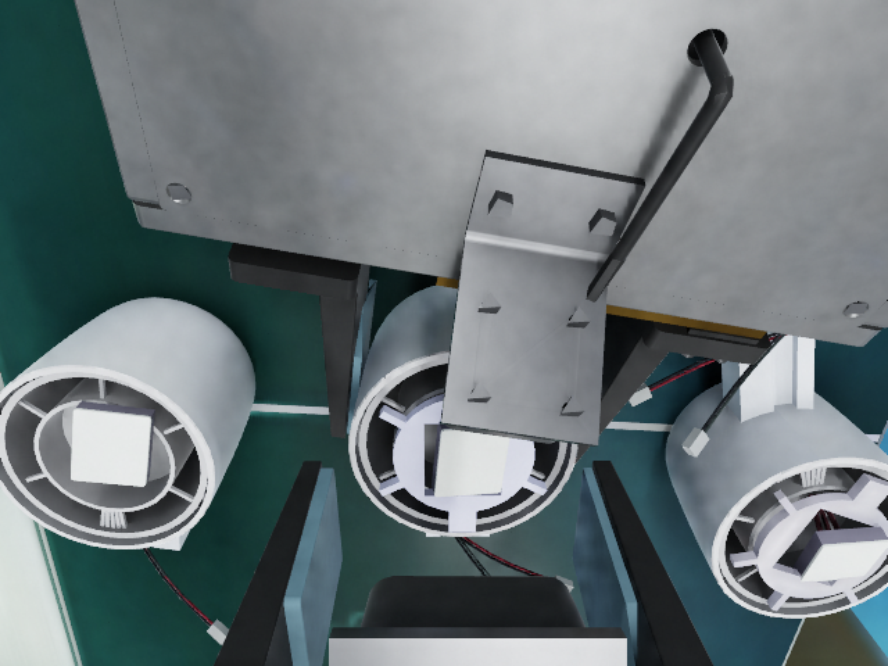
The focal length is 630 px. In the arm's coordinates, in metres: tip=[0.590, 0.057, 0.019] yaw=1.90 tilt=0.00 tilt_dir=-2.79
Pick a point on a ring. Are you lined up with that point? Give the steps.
Ring: pixel (407, 451)
Where the gripper would land: (455, 474)
Error right in the picture ≈ -0.013 m
Error up in the picture ≈ 0.005 m
Picture right, in the arm's axes = (cos(yaw), sin(yaw)) = (cos(1.90), sin(1.90)) = (-0.323, 0.946)
Picture up, in the arm's axes = (-sin(yaw), cos(yaw)) = (-0.946, -0.323)
Move = error right × picture right + error up × picture up = -0.013 × (-0.323, 0.946) + 0.005 × (-0.946, -0.323) = (-0.001, -0.014) m
Goal = tip + move = (0.590, 0.057) + (-0.001, -0.014) = (0.589, 0.043) m
Distance to move = √((-0.001)² + (-0.014)²) = 0.014 m
Lined up (within 0.02 m)? 0.014 < 0.02, so yes
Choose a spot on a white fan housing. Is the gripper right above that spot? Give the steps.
White fan housing: pixel (158, 446)
Where the gripper would land: (455, 474)
Error right in the picture ≈ -0.088 m
Error up in the picture ≈ -0.006 m (measured in the arm's xy plane; from this camera angle, the point appears above the landing spot)
Picture right, in the arm's axes = (cos(yaw), sin(yaw)) = (cos(1.90), sin(1.90)) = (-0.323, 0.946)
Picture up, in the arm's axes = (-sin(yaw), cos(yaw)) = (-0.946, -0.323)
Move = error right × picture right + error up × picture up = -0.088 × (-0.323, 0.946) + (-0.006) × (-0.946, -0.323) = (0.034, -0.081) m
Goal = tip + move = (0.590, 0.057) + (0.034, -0.081) = (0.624, -0.024) m
Distance to move = √(0.034² + (-0.081)²) = 0.088 m
Lined up (within 0.02 m)? 0.088 ≥ 0.02, so no
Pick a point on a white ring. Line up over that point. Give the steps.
White ring: pixel (786, 530)
Where the gripper would land: (455, 474)
Error right in the picture ≈ 0.094 m
Error up in the picture ≈ -0.023 m
Picture right, in the arm's axes = (cos(yaw), sin(yaw)) = (cos(1.90), sin(1.90)) = (-0.323, 0.946)
Picture up, in the arm's axes = (-sin(yaw), cos(yaw)) = (-0.946, -0.323)
Move = error right × picture right + error up × picture up = 0.094 × (-0.323, 0.946) + (-0.023) × (-0.946, -0.323) = (-0.009, 0.096) m
Goal = tip + move = (0.590, 0.057) + (-0.009, 0.096) = (0.581, 0.153) m
Distance to move = √((-0.009)² + 0.096²) = 0.096 m
Lined up before moving (within 0.02 m)? 0.096 ≥ 0.02, so no
